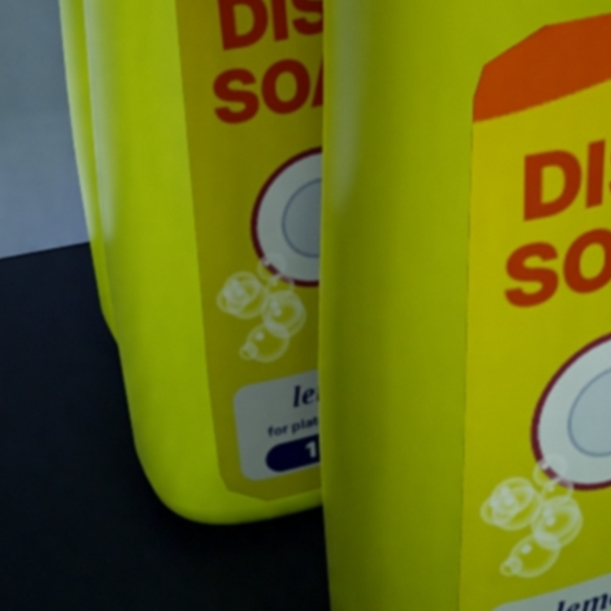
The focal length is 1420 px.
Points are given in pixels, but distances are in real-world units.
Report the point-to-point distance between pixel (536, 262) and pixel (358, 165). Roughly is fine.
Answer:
3 centimeters
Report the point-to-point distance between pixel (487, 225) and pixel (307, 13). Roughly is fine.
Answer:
8 centimeters
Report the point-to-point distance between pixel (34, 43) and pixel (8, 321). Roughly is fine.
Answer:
9 centimeters
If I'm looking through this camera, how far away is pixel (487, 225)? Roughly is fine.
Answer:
22 centimeters
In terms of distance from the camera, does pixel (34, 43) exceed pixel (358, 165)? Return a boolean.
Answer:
true
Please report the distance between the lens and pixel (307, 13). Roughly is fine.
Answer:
28 centimeters
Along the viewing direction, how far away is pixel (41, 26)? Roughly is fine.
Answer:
43 centimeters
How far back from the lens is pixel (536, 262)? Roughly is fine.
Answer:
22 centimeters
